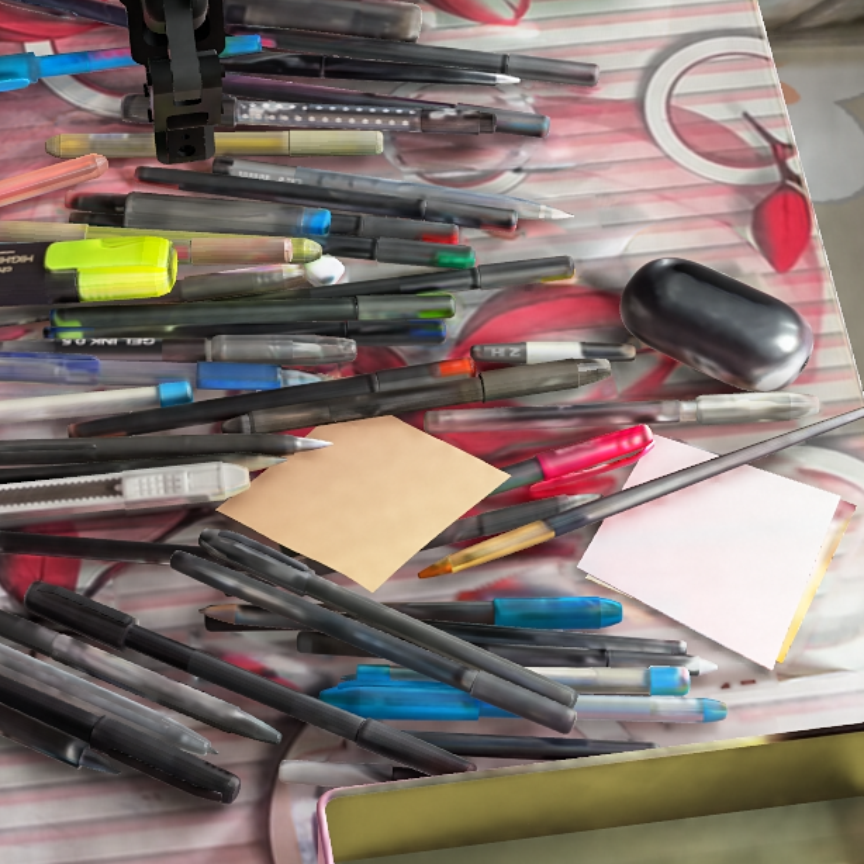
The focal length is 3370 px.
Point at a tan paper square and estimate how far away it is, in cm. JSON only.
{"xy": [382, 511], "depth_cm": 125.9}
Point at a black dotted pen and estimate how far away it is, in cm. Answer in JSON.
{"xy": [328, 111], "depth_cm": 138.7}
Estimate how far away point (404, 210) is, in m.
1.36
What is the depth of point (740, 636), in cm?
123.1
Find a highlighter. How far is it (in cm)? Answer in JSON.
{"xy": [13, 286], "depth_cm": 132.5}
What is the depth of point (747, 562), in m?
1.25
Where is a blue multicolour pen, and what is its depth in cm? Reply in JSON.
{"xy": [94, 61], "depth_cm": 141.0}
